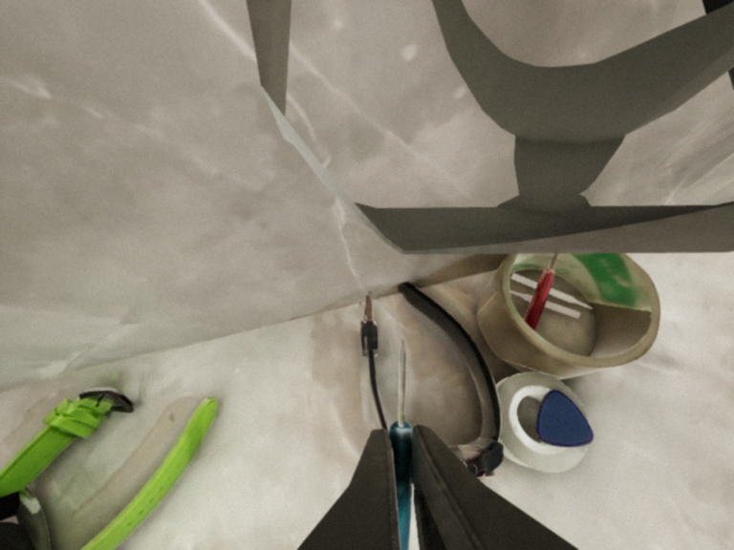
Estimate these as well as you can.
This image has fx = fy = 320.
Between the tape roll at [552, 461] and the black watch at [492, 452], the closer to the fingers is the black watch.
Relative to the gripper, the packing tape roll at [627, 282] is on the right.
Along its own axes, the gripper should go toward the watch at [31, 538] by 19.5 centimetres to the left and 11.0 centimetres down.
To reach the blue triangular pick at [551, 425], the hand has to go right.
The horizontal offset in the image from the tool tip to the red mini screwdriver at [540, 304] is 9.8 centimetres to the right.
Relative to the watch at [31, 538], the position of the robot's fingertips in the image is higher.
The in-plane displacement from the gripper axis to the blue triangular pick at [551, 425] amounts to 9.2 centimetres to the right and 5.0 centimetres down.
